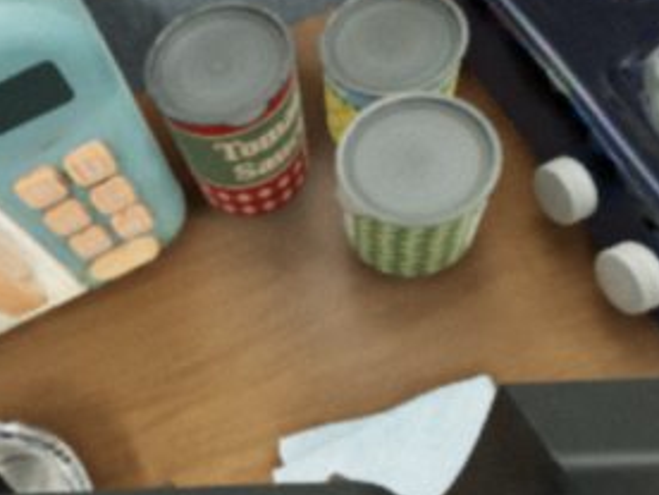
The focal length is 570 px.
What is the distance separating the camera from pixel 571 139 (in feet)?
0.871

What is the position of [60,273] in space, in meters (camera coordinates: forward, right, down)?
(0.253, -0.129, 0.013)

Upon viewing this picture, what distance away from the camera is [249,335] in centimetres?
26.7

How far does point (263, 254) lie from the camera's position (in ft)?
0.936

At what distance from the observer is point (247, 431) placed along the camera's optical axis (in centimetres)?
24.8

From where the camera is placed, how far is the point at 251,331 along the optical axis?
0.268m

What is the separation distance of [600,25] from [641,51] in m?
0.020

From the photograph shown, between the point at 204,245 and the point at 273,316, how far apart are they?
55 mm

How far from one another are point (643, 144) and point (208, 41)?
17.9cm

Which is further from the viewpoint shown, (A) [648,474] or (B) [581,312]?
(B) [581,312]

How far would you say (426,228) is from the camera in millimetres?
228

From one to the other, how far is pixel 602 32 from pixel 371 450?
203mm

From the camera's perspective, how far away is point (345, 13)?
0.919 ft

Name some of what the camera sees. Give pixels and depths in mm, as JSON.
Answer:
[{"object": "tomato sauce can", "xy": [232, 72], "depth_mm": 237}, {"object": "yellow can", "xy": [397, 58], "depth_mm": 267}]

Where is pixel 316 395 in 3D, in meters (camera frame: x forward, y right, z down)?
(0.254, -0.009, 0.067)

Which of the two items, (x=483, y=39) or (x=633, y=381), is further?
(x=483, y=39)

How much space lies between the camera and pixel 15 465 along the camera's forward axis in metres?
0.242
